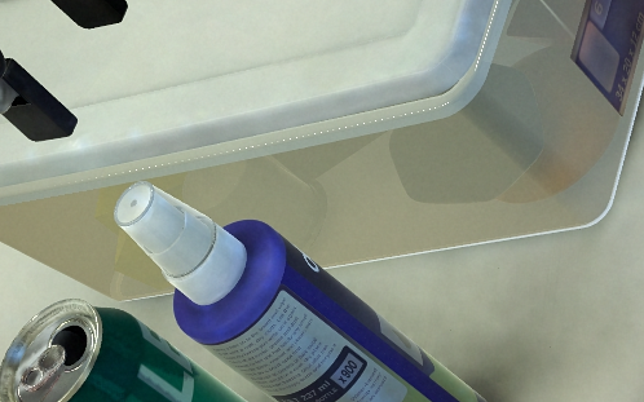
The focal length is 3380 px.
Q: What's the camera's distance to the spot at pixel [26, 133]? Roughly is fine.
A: 4 feet
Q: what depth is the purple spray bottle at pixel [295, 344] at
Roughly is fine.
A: 4 feet
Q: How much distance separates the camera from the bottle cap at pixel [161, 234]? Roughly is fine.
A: 4 feet
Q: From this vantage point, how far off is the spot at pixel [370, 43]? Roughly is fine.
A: 4 feet
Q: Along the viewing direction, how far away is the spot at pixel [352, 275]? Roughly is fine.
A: 5 feet
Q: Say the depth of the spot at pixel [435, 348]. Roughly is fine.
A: 4 feet
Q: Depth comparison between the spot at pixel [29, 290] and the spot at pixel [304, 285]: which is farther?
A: the spot at pixel [29, 290]
